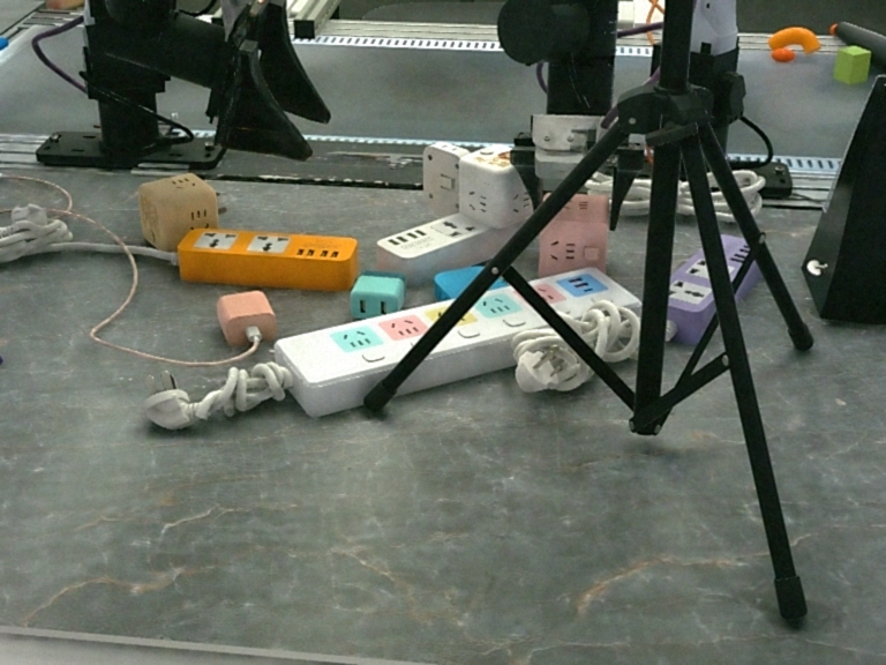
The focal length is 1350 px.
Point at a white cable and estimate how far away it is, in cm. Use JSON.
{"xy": [88, 245], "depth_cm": 126.8}
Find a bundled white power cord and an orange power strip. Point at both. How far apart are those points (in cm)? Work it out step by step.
Bundled white power cord: at (10, 240), depth ≈ 124.1 cm
Orange power strip: at (232, 261), depth ≈ 120.7 cm
Gap across the image ≈ 21.0 cm
Depth gap = 124.1 − 120.7 = 3.4 cm
Total distance = √(gap across the image² + depth gap²) = √(21.0² + 3.4²) = 21.3 cm
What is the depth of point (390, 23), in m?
1.945
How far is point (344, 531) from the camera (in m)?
0.898
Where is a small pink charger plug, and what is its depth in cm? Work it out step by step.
Position in the image: (252, 315)
Edge pixels: (220, 322), (274, 314)
Apparent size = √((274 − 220)² + (322 − 314)²) = 55 px
True size ≈ 4.5 cm
Distance from the camera = focal length × true size / apparent size = 1350 × 4.5 / 55 = 110.5 cm
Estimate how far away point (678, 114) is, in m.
0.842
